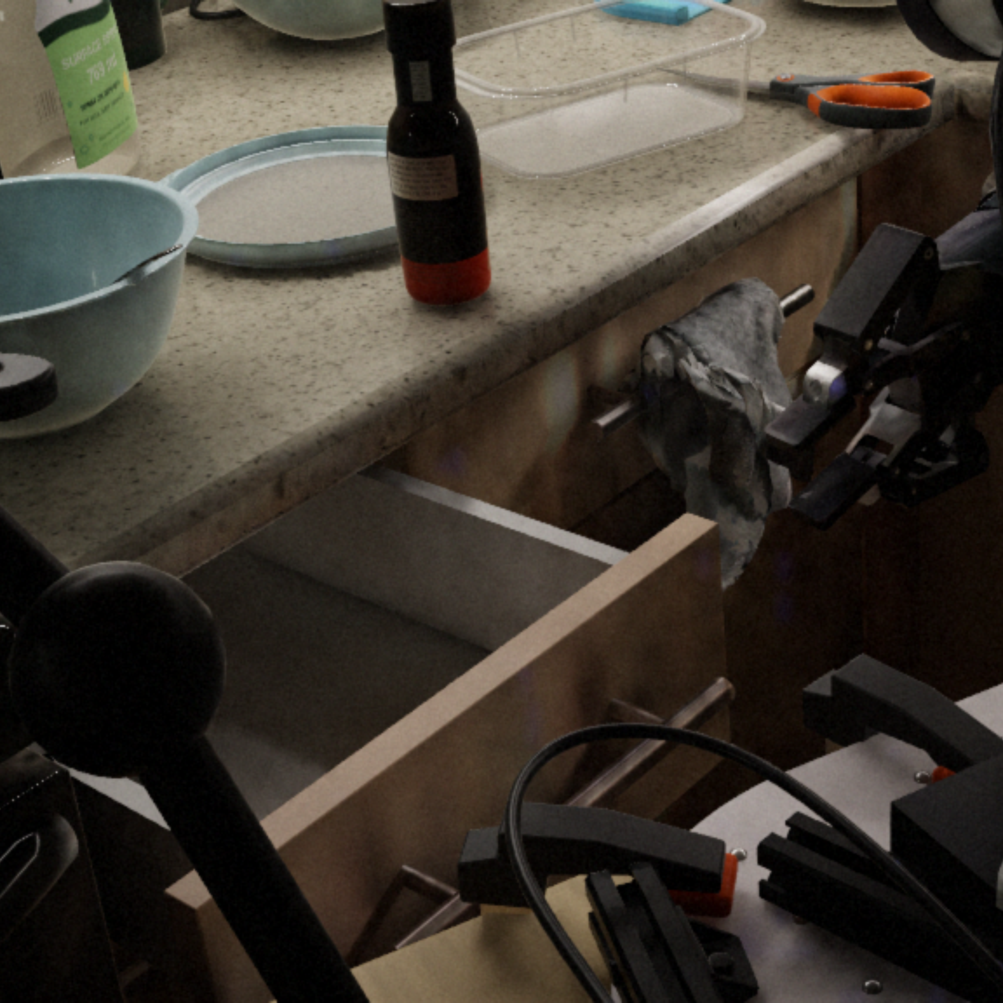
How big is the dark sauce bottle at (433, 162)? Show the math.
Actual span ≈ 12.8 cm
Endpoints: (422, 55), (449, 304)
Apparent span = √((449 − 422)² + (304 − 55)²) = 250 px
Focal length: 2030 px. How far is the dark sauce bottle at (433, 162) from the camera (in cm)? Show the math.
Distance = focal length × actual span / apparent span = 2030 × 12.8 / 250 = 103.9 cm
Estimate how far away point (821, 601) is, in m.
1.404
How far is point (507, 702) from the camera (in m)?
0.812
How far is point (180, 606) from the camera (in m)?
0.401
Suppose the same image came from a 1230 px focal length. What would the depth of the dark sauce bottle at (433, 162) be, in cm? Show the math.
Distance = focal length × actual span / apparent span = 1230 × 12.8 / 250 = 63.0 cm
